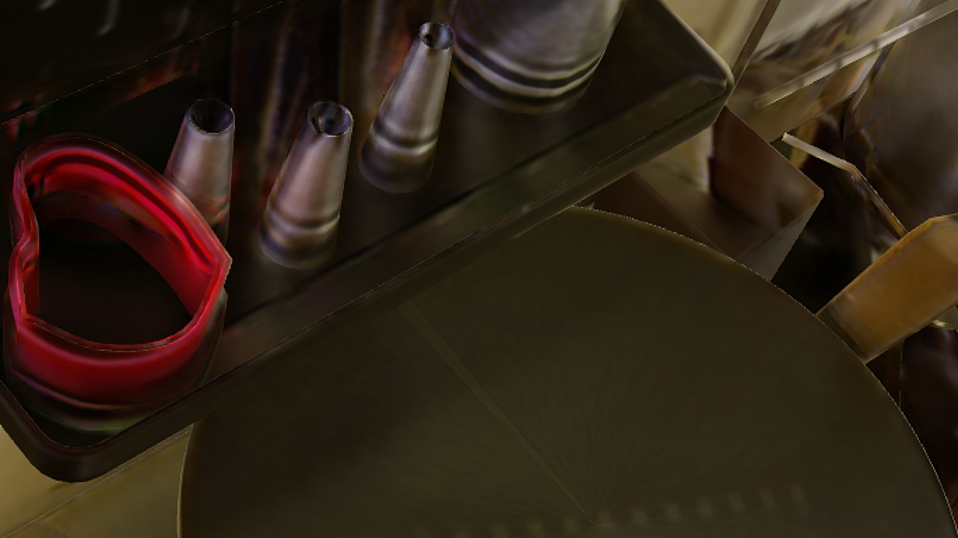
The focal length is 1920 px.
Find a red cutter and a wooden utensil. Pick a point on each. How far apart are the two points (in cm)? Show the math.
Red cutter: pixel (87, 190), depth ≈ 49.8 cm
Wooden utensil: pixel (887, 291), depth ≈ 78.9 cm
Offset in the image plane ≈ 26.1 cm
Depth offset = 78.9 - 49.8 = 29.1 cm
Distance = √(offset in the image plane² + depth offset²) = √(26.1² + 29.1²) = 39.1 cm
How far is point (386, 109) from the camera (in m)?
0.524
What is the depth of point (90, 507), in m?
0.798
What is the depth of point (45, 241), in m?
0.502
